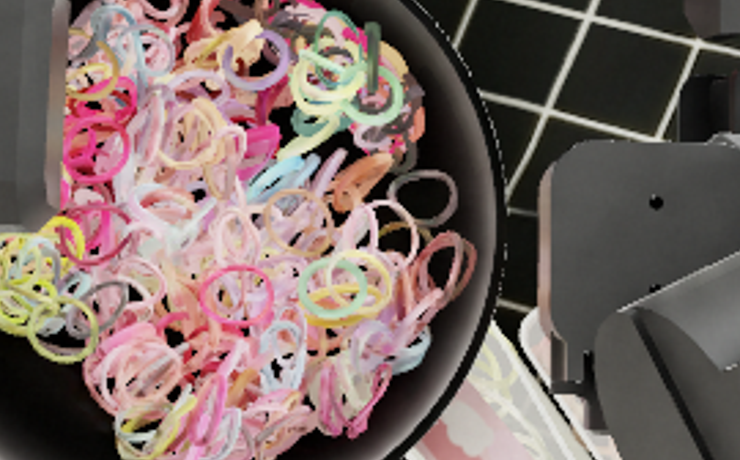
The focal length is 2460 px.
> Estimate the camera's range to the point at 713,406. I need it in millimeters.
470 millimetres
> Of the two, the point at 278,45 and the point at 738,83, which is closest to the camera?
the point at 738,83
> From the camera's point of view, is the point at 354,64 more than 1500 millimetres away?
no
